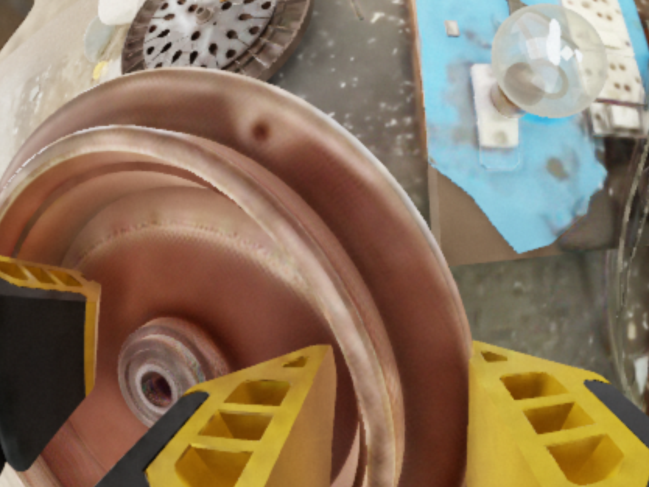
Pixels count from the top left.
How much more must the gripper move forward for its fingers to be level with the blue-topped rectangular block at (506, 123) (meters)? Approximately 0.155 m.
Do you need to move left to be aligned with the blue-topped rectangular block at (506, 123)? no
